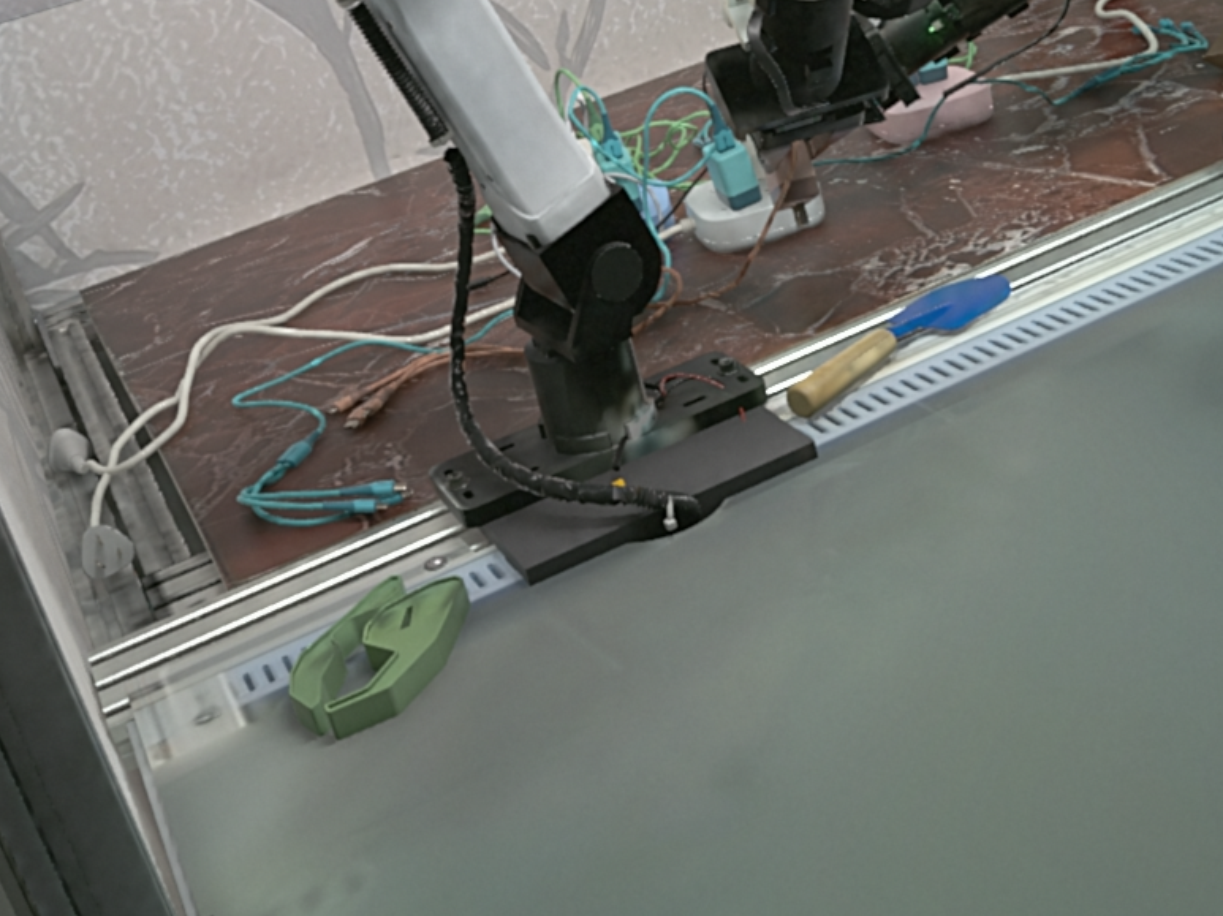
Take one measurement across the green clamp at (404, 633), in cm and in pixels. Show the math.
Physical size ≈ 11.3 cm
Edge pixels: (302, 726), (463, 582)
Size in pixels = √((463 - 302)² + (726 - 582)²) = 216 px
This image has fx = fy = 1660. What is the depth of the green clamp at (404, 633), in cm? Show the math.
Depth = focal length × physical size / size in pixels = 1660 × 11.3 / 216 = 86.8 cm
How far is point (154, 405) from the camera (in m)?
1.27
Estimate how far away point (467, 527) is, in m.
0.94
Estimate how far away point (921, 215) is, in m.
1.24
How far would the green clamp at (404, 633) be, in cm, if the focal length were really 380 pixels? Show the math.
Depth = focal length × physical size / size in pixels = 380 × 11.3 / 216 = 19.9 cm
